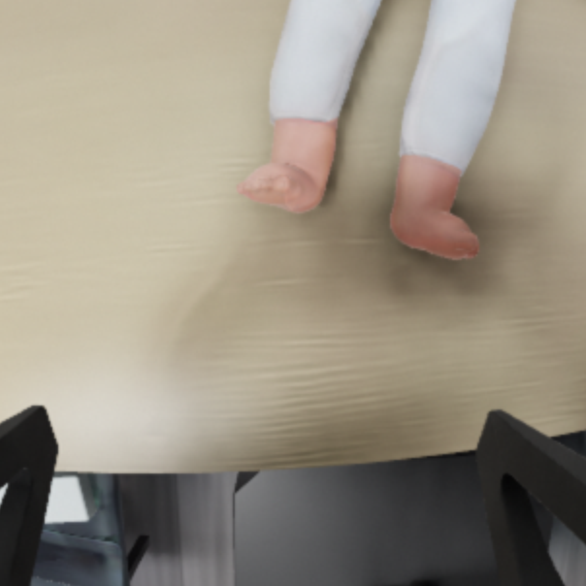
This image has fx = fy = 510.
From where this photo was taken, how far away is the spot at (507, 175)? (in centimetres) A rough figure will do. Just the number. 34
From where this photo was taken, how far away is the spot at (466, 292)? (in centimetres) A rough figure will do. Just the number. 34
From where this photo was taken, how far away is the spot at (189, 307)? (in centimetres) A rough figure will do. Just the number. 33
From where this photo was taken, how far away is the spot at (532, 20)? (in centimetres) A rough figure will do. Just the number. 35
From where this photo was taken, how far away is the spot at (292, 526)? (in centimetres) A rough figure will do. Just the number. 81
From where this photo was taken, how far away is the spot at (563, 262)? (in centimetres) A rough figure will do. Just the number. 34
